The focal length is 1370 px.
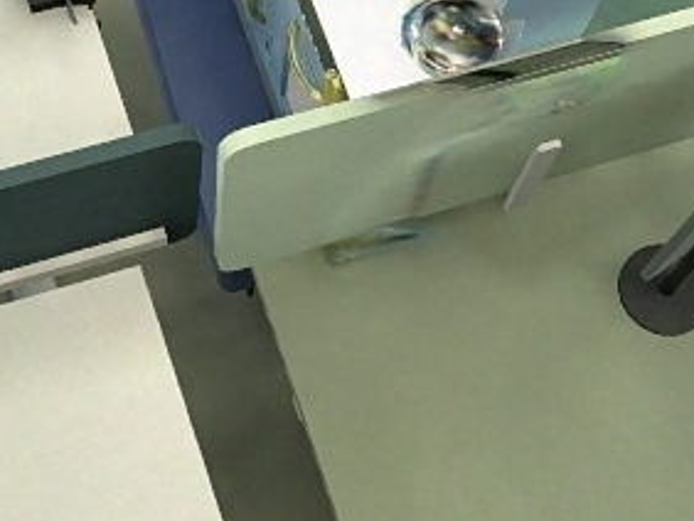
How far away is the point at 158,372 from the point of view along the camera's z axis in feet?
4.92

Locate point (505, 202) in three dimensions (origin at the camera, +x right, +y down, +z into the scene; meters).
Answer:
(0.202, -0.074, 1.743)

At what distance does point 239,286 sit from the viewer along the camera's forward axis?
75.77 inches

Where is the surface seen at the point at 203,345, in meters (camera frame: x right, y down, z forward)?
(-0.239, 0.140, 2.291)

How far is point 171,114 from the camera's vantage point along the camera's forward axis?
6.400 feet

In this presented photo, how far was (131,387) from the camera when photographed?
149.1 cm

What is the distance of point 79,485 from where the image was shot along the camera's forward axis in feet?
4.76

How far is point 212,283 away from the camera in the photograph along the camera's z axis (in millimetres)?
2328

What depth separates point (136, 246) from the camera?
154.9 centimetres

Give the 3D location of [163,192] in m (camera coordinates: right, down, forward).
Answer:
(-0.196, -0.073, 1.464)

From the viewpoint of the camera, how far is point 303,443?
2.25 metres

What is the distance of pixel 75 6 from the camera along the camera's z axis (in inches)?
64.18

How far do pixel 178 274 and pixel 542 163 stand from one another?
886 mm
